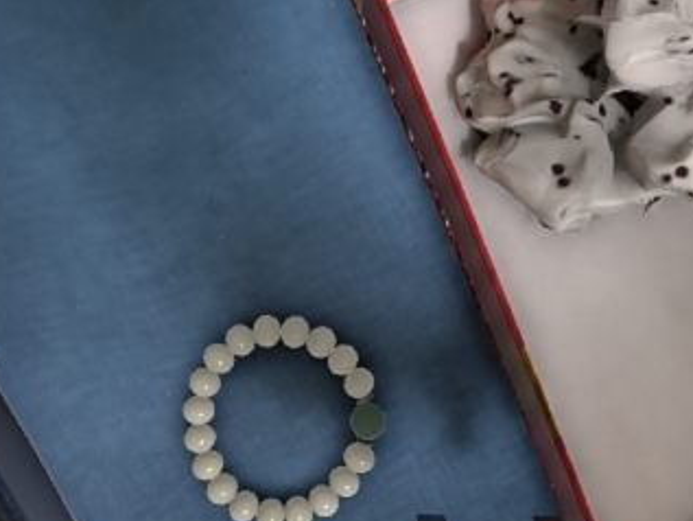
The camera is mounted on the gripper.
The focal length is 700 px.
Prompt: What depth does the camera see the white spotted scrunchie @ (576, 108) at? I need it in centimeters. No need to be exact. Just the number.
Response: 19

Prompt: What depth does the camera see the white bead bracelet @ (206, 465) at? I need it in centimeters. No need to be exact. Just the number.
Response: 22

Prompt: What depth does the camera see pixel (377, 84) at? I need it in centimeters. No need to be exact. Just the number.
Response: 23

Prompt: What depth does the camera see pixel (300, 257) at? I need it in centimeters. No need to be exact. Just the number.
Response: 23

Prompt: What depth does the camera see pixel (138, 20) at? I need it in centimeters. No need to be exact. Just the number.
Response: 22

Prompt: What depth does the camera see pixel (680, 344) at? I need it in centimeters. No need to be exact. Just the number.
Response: 23

